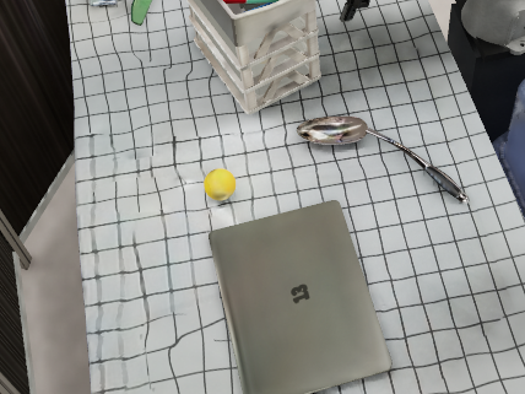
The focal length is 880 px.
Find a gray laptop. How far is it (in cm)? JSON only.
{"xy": [290, 307], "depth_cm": 133.6}
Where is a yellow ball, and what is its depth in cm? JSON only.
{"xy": [221, 188], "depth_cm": 143.2}
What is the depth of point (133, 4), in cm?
173.3
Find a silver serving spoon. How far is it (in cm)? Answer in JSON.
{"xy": [324, 135], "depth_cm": 152.3}
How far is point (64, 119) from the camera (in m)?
2.267
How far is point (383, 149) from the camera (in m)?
1.502
